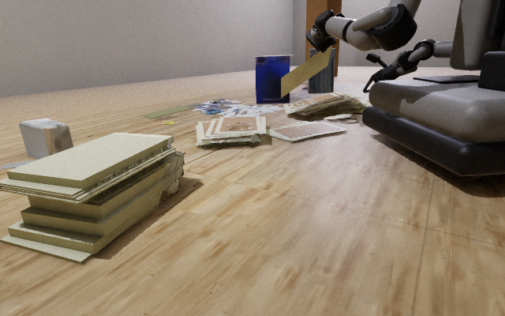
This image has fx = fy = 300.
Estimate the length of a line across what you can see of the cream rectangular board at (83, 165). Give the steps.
Actual size ≈ 27.3 cm
Edges: (36, 183), (169, 135)
Size in the image = √((169 - 36)² + (183 - 135)²) = 141 px
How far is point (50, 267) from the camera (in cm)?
46.2
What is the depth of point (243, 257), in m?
0.468
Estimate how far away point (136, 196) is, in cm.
57.4
